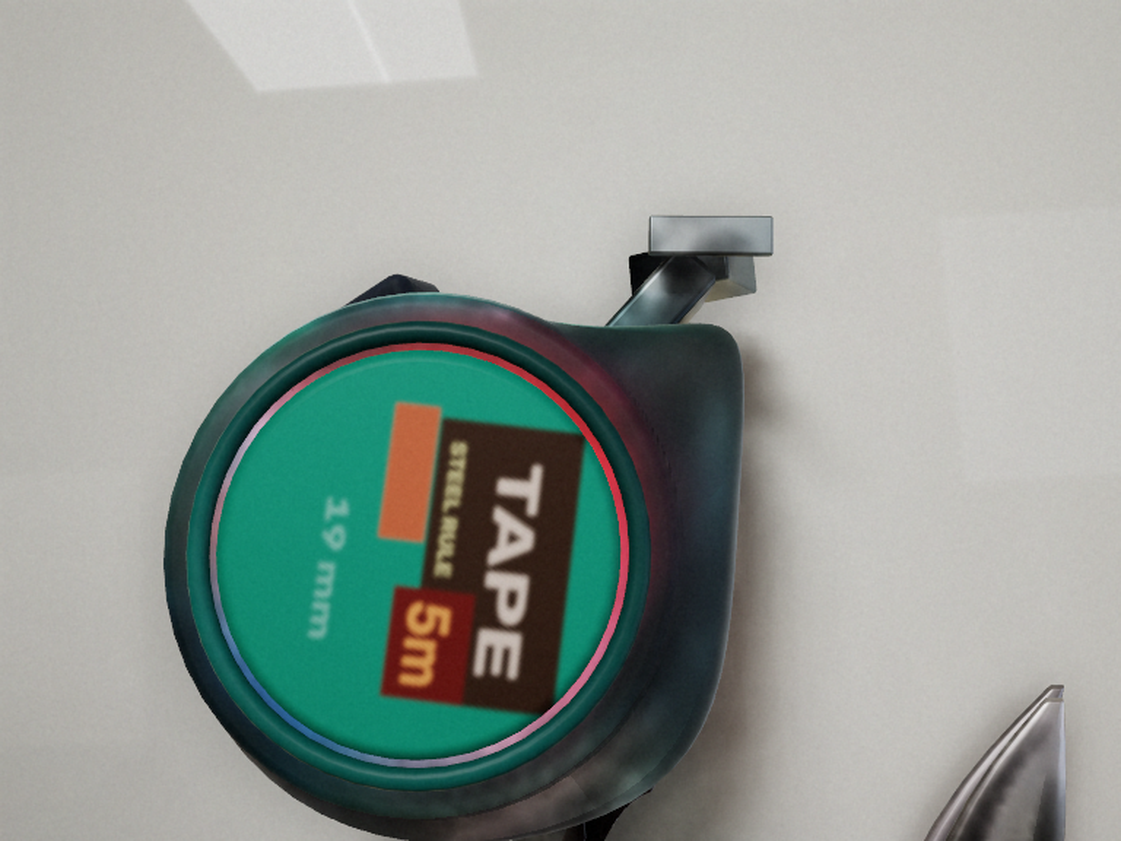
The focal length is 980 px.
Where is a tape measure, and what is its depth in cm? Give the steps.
Pixel: (428, 640)
Edges: (176, 480), (737, 545)
Size in pixels = √((737 - 176)² + (545 - 480)²) = 565 px
Actual size ≈ 6.4 cm
Depth = focal length × actual size / size in pixels = 980 × 6.4 / 565 = 11.1 cm
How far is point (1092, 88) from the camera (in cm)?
15.6
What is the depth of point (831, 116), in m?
0.16
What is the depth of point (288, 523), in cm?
10.9
